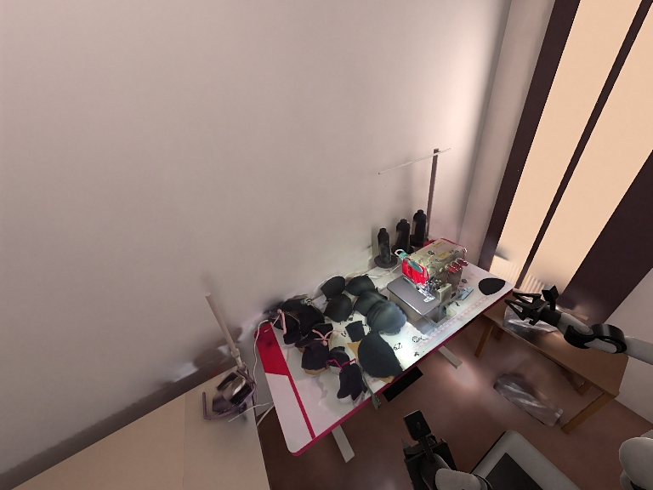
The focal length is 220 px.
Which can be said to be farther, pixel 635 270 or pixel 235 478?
pixel 635 270

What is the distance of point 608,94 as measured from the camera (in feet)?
2.860

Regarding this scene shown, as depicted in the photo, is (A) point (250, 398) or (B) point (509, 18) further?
(B) point (509, 18)

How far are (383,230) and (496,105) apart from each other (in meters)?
0.969

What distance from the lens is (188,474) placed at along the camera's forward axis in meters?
0.688

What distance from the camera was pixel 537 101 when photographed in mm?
1051

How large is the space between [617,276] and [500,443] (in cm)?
97.6

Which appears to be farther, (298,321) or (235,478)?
(298,321)

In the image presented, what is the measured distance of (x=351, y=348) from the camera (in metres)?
0.922

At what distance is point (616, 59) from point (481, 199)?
75.9 centimetres

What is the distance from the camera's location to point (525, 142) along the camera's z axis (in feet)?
3.762

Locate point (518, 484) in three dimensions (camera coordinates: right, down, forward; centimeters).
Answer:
(81.0, 101.1, 92.0)

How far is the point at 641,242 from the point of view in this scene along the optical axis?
0.940 meters

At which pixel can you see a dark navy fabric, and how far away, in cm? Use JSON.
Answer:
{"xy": [372, 362], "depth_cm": 85.0}

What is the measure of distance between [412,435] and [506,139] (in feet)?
4.958

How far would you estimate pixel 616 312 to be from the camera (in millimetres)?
1104

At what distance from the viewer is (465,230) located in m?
1.663

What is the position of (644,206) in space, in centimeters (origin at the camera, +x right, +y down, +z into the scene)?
(131.2, -15.9, 89.7)
